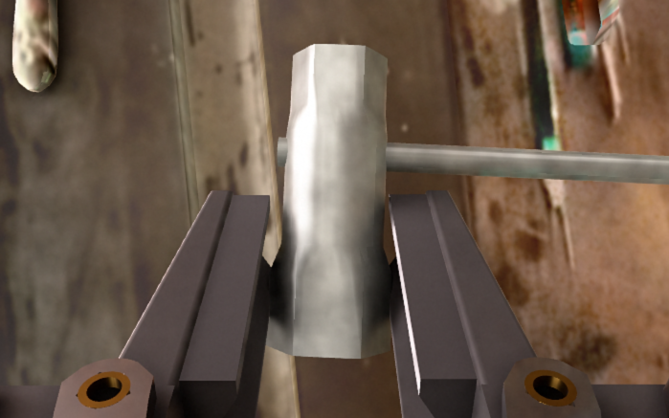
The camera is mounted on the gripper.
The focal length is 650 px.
Who is nearer to the camera, pixel (361, 255) or the paint brush seen at (38, 23)?
Answer:
pixel (361, 255)
Who is nearer to the camera, pixel (167, 177) or pixel (239, 279)?
Answer:
pixel (239, 279)
Who is nearer to the camera, pixel (570, 265) or pixel (330, 182)?
Answer:
pixel (330, 182)
Tell me the distance from the viewpoint to pixel (364, 392). Answer in centimetres. Round it.
Answer:
20
Distance of pixel (2, 78) from the lens? Answer in centimetres. Round it.
Answer:
20
